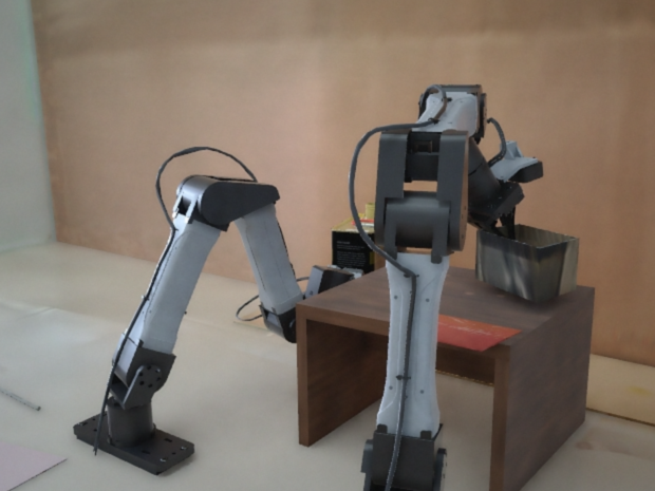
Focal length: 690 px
the thin red panel @ x=451, y=331-to-pixel x=142, y=221 depth gap (m): 1.21
pixel x=297, y=157 distance from viewpoint (m): 1.68
the small open-topped box @ x=524, y=265 z-depth (m): 0.93
